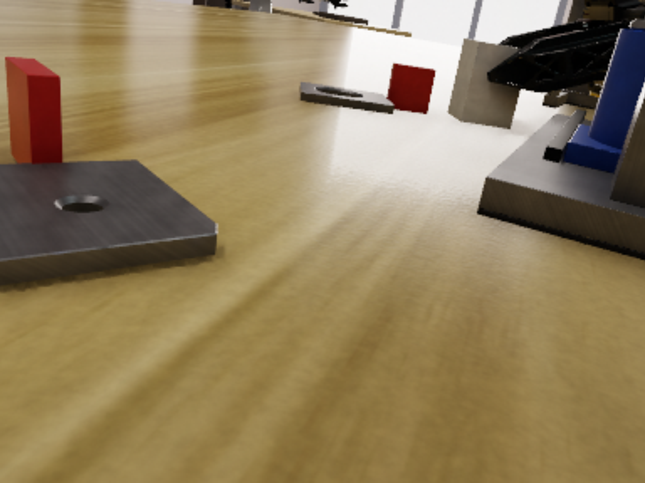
### Work out whether the small plate at (x=31, y=195) or the white block at (x=476, y=64) is the more distant one. Use a full sentence.
For the small plate at (x=31, y=195) versus the white block at (x=476, y=64), the deeper object is the white block.

### I'd like the distance from the camera to the large plate at (x=402, y=93). Use a full sentence.
Judging by eye, the large plate at (x=402, y=93) is 0.339 m from the camera.

### How far off is point (x=304, y=94) from whoever took this picture? Use a full sentence.
The depth of point (x=304, y=94) is 0.320 m.

### Please give distance of point (x=34, y=146) from the large plate at (x=402, y=93). Use a full sentence.
Between point (x=34, y=146) and the large plate at (x=402, y=93), the distance is 0.237 m.

### Tell me the distance from the viewpoint to point (x=34, y=146). Use a full sentence.
Relative to the camera, point (x=34, y=146) sits at a depth of 0.142 m.

